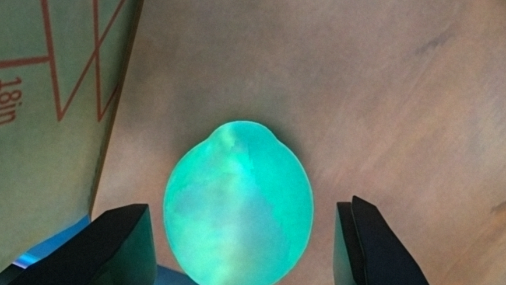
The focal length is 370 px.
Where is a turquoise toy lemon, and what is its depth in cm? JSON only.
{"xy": [238, 183], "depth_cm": 10.0}
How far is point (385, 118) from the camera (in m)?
0.130
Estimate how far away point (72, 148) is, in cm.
13.2
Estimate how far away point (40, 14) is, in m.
0.090
